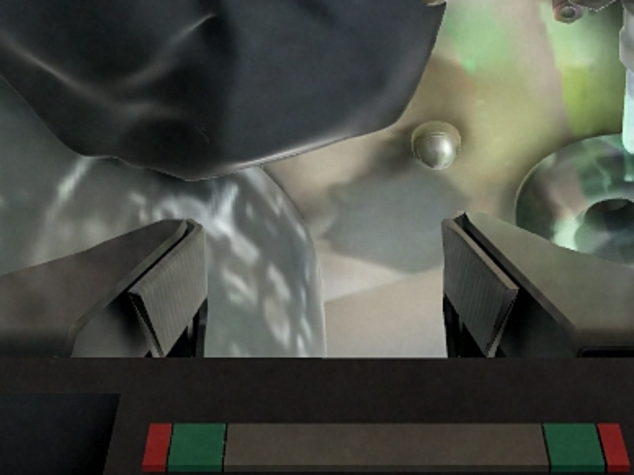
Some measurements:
Estimate the true distance between the black cloth at (115, 66) and the spot at (169, 134). Answer in a sentence. Measured point to point, the black cloth at (115, 66) and the spot at (169, 134) are 3 centimeters apart.
Q: distance between the spot at (93, 33) and the spot at (214, 464)? Answer in a sentence. Measured in 3D, the distance from the spot at (93, 33) to the spot at (214, 464) is 20 centimeters.
How far from the camera would you say the black cloth at (115, 66) is? Answer in a sentence. The black cloth at (115, 66) lies at roughly 31 centimeters from the camera.
Is the spot at (227, 106) less than 20 centimeters from the camera? no
